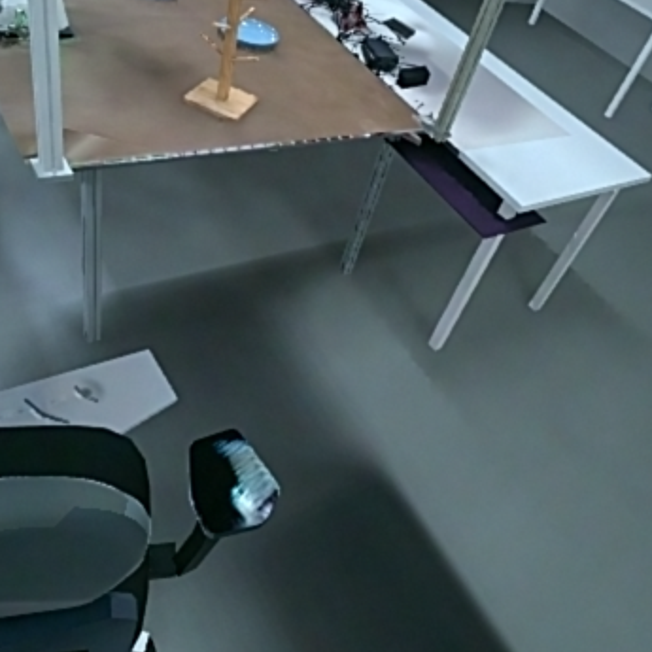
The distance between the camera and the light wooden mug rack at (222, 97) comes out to 173 cm.
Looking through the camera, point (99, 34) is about 184 cm away.
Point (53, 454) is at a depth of 127 cm.
